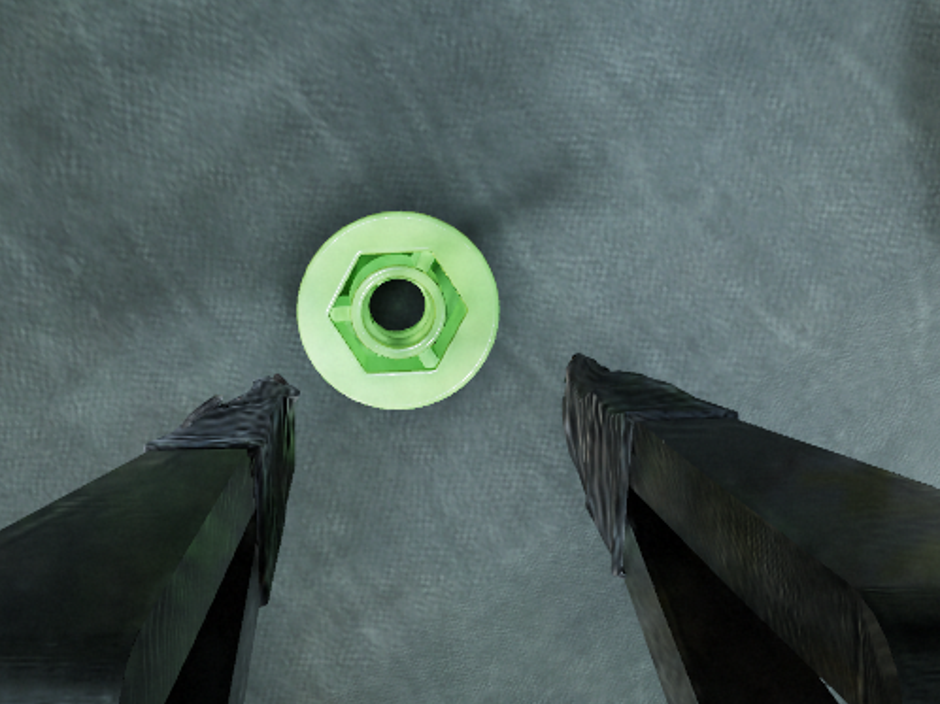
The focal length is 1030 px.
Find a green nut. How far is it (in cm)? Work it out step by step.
Position in the image: (450, 323)
Opposite edges: (327, 381), (468, 239)
Apparent size = √((468 − 327)² + (381 − 239)²) = 200 px
Actual size ≈ 3.4 cm
Distance = focal length × actual size / apparent size = 1030 × 3.4 / 200 = 17.5 cm
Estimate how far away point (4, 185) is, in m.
0.184
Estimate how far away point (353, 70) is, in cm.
18.2
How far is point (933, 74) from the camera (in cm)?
18.3
